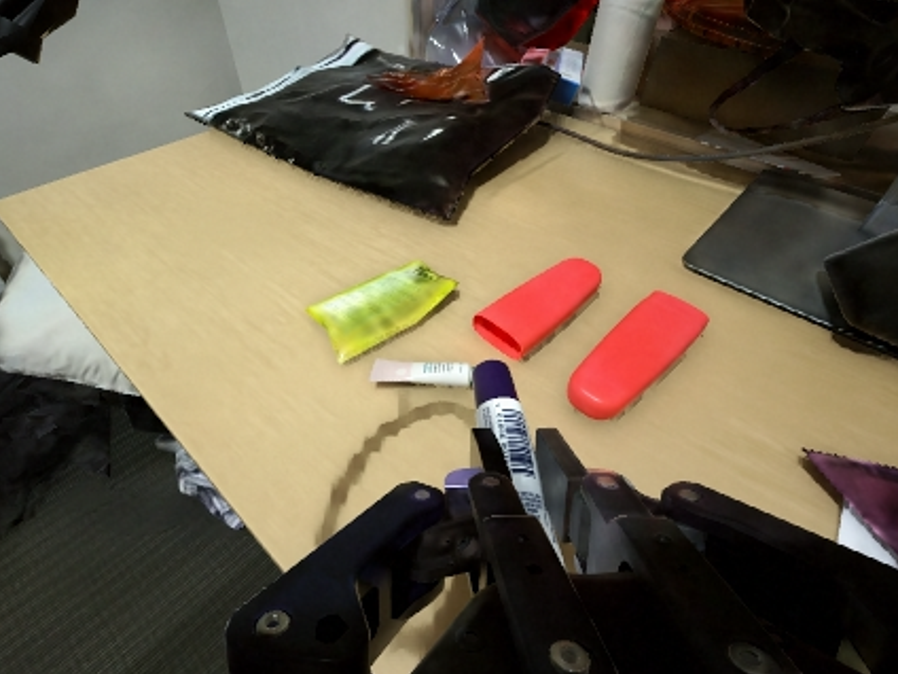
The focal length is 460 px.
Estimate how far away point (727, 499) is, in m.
0.113
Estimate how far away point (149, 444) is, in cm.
114.6
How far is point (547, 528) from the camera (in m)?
0.149
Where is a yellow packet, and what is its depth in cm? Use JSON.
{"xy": [352, 327], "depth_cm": 30.7}
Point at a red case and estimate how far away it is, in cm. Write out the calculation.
Position in the image: (674, 329)
Edges: (610, 330), (658, 379)
Span in the image = √((658 - 610)² + (379 - 330)²) = 69 px
Actual span ≈ 4.0 cm
Distance from the camera = focal length · actual span / span in the image = 460 · 4.0 / 69 = 26.7 cm
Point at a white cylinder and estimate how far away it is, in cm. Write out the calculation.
Position in the image: (630, 43)
Edges: (593, 30), (649, 48)
Span in the image = √((649 - 593)² + (48 - 30)²) = 59 px
Actual span ≈ 6.3 cm
Distance from the camera = focal length · actual span / span in the image = 460 · 6.3 / 59 = 49.1 cm
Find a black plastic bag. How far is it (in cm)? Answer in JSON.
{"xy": [407, 151], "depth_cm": 44.1}
